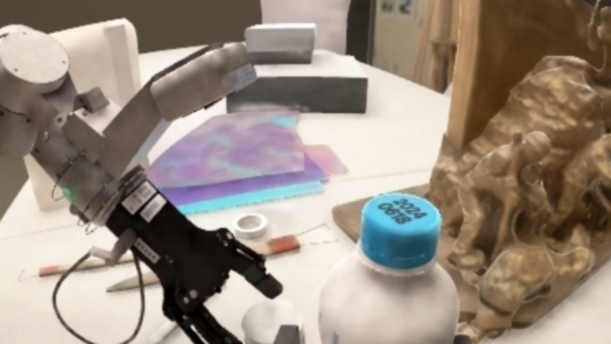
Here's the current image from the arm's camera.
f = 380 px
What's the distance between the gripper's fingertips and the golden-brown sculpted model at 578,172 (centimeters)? 36.5
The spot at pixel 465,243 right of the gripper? yep
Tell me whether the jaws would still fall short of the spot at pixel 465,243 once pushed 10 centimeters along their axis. yep
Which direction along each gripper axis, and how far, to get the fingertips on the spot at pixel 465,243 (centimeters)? right by 9.6, down by 4.9, forward by 21.4
